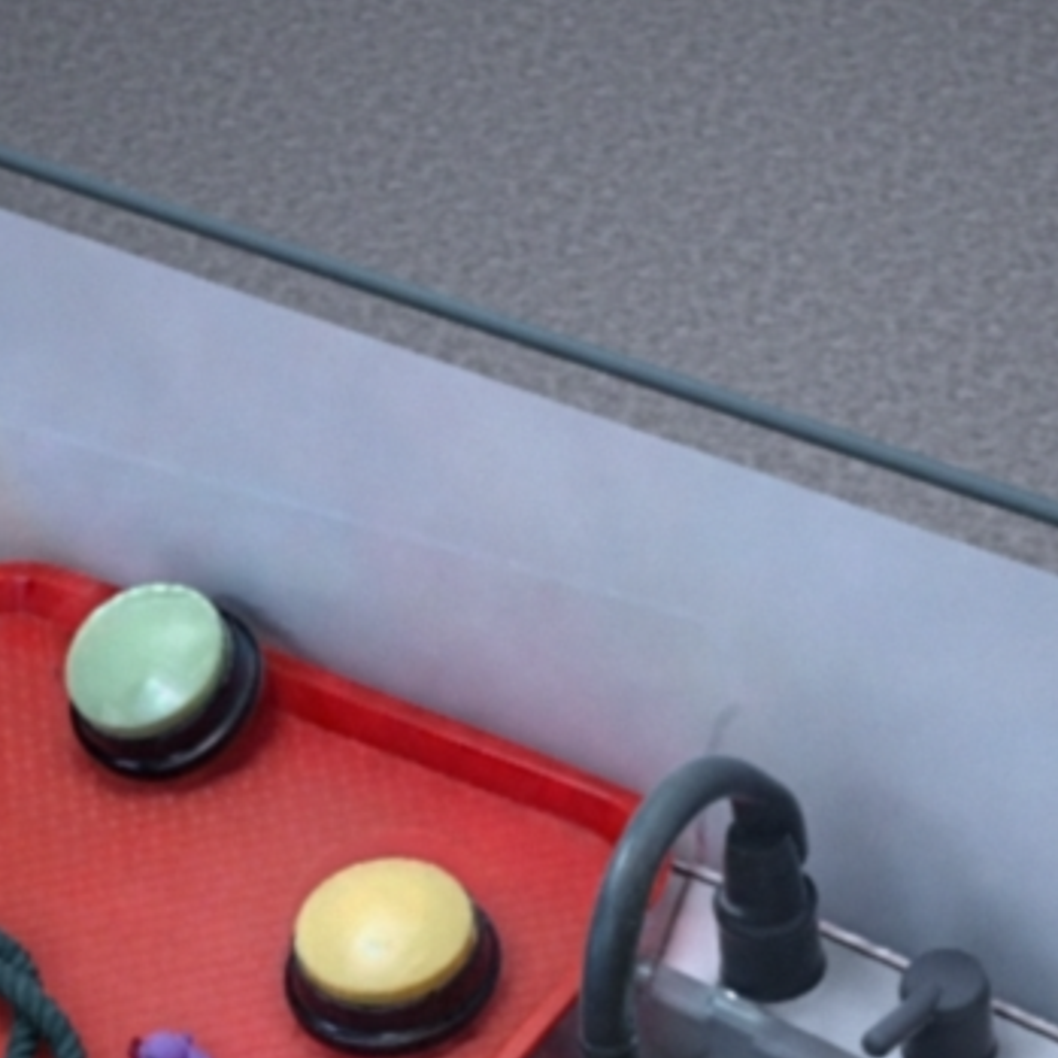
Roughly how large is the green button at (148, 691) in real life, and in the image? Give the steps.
Physical span: about 8.5 cm
Endpoints: (88, 753), (228, 612)
Span in pixels = sqrt((228 - 88)^2 + (753 - 612)^2) = 199 px
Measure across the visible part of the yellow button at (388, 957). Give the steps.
Physical span: about 8.5 cm
Endpoints: (288, 957), (502, 957)
Span in pixels = 502 - 288 = 214 px
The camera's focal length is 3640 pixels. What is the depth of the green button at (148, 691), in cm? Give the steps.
Depth = focal length * physical span / span in pixels = 3640 * 8.5 / 199 = 155.5 cm
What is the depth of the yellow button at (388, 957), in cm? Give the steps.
Depth = focal length * physical span / span in pixels = 3640 * 8.5 / 214 = 144.6 cm
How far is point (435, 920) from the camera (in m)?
1.445
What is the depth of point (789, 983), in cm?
145.0
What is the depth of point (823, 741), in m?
1.429
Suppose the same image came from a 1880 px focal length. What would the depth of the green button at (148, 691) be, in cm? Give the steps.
Depth = focal length * physical span / span in pixels = 1880 * 8.5 / 199 = 80.3 cm
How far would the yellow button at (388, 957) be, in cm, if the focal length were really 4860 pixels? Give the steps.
Depth = focal length * physical span / span in pixels = 4860 * 8.5 / 214 = 193.0 cm
